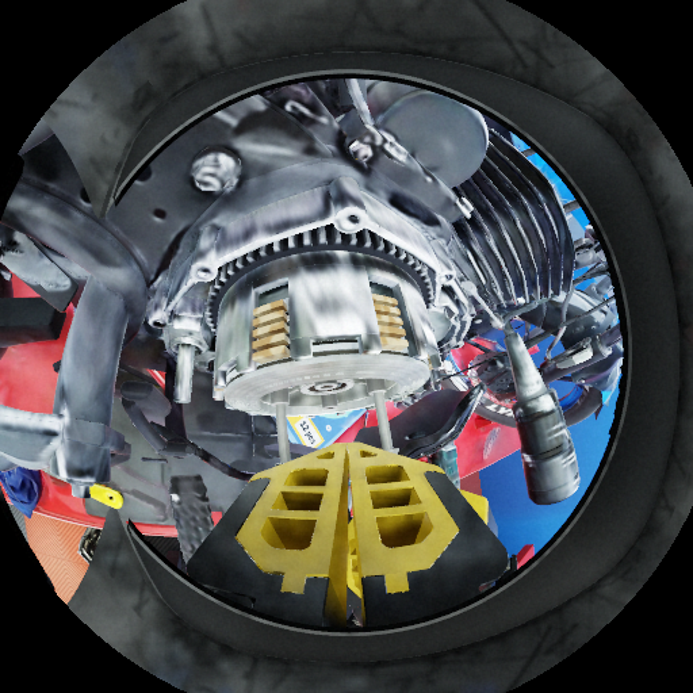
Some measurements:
**Question:** From the camera's point of view, is the clutch basket at (347, 278) more than 7 inches away?
**Answer:** no

**Question:** From the camera's point of view, is the long silver bolt at (280, 425) more than 10 inches away?
**Answer:** no

**Question:** From the camera's point of view, is the point at (431, 571) more than 0.68 inches away?
**Answer:** yes

**Question:** From the camera's point of view, is the point at (240, 402) more than 3.7 inches away?
**Answer:** yes

